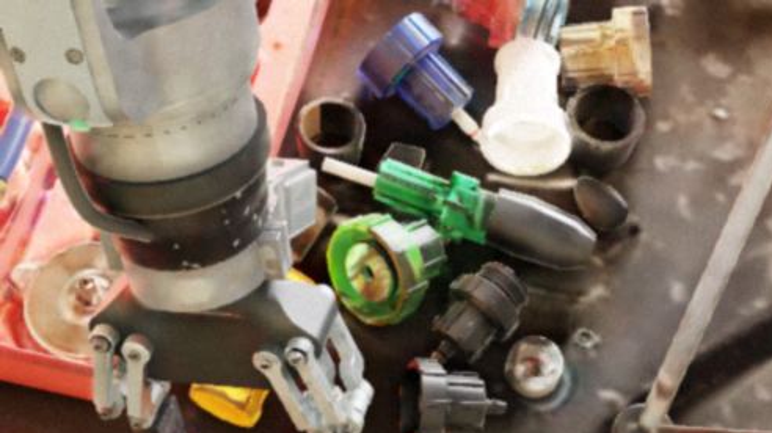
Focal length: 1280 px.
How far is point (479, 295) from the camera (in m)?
0.696
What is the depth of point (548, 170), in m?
0.775
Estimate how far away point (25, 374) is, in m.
0.666
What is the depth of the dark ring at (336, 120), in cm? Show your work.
Real span ≈ 4.8 cm
Edges: (329, 97), (329, 178)
Span in the image = 178 − 97 = 81 px
Distance = focal length × real span / span in the image = 1280 × 4.8 / 81 = 75.9 cm
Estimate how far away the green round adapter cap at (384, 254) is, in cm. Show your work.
Real span ≈ 6.1 cm
Edges: (350, 310), (407, 219)
Span in the image = √((407 − 350)² + (310 − 219)²) = 107 px
Distance = focal length × real span / span in the image = 1280 × 6.1 / 107 = 73.0 cm
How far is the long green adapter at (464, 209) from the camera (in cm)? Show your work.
Real span ≈ 16.2 cm
Edges: (323, 162), (591, 251)
Span in the image = √((591 − 323)² + (251 − 162)²) = 282 px
Distance = focal length × real span / span in the image = 1280 × 16.2 / 282 = 73.5 cm
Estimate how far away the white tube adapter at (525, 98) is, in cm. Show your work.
Real span ≈ 8.2 cm
Edges: (525, 39), (525, 175)
Span in the image = 175 − 39 = 136 px
Distance = focal length × real span / span in the image = 1280 × 8.2 / 136 = 77.2 cm
